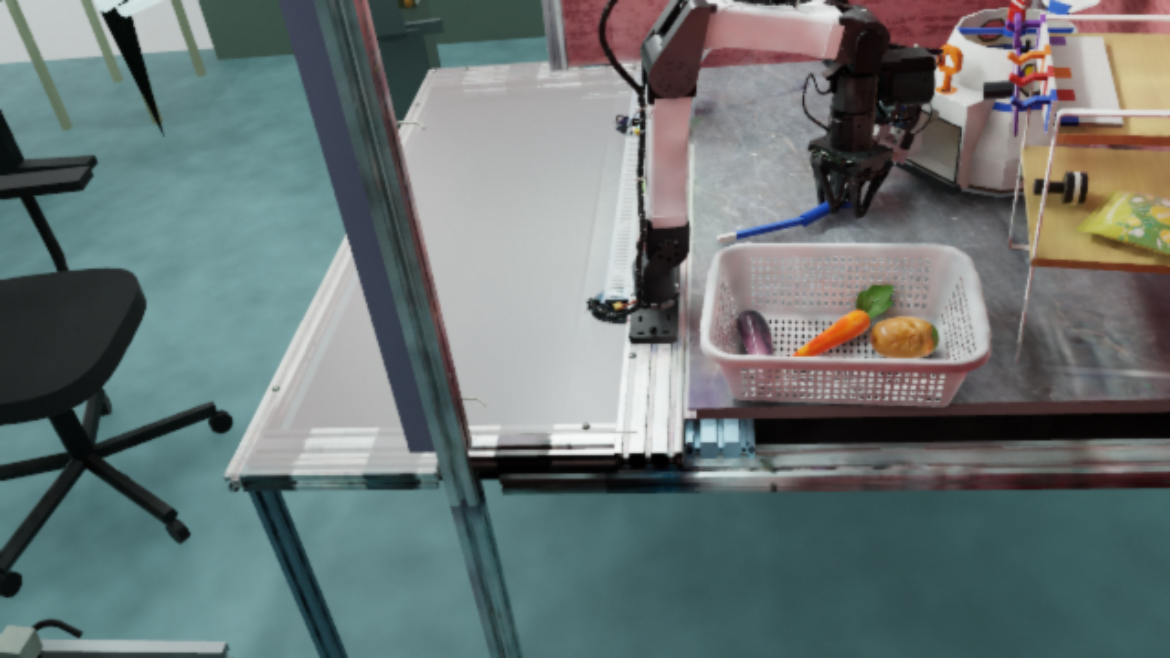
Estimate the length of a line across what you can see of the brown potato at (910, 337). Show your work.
Actual size ≈ 8.9 cm
Edges: (870, 337), (939, 337)
Apparent size = 939 - 870 = 69 px
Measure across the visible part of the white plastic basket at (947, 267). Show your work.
Actual size ≈ 35.7 cm
Edges: (700, 325), (990, 325)
Apparent size = 990 - 700 = 290 px
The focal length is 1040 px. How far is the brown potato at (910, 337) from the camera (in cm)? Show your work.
Depth = focal length × actual size / apparent size = 1040 × 8.9 / 69 = 134.1 cm
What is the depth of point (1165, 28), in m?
1.574
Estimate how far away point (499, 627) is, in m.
1.555
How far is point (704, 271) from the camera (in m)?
1.635
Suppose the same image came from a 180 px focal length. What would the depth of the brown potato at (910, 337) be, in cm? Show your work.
Depth = focal length × actual size / apparent size = 180 × 8.9 / 69 = 23.2 cm
